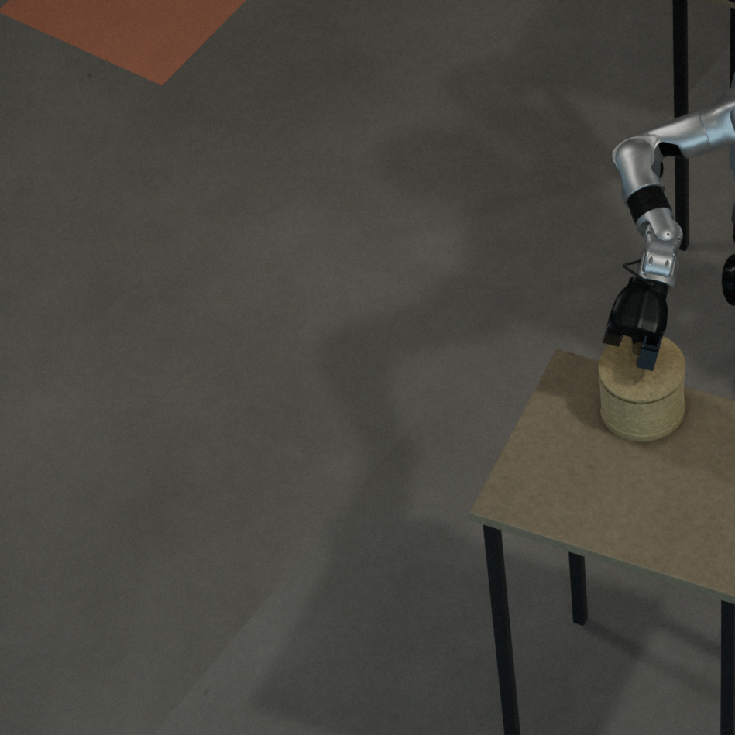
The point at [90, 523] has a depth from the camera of 5.34 m.
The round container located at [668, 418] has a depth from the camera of 4.41 m.
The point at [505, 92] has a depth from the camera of 5.96 m.
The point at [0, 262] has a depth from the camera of 5.78 m.
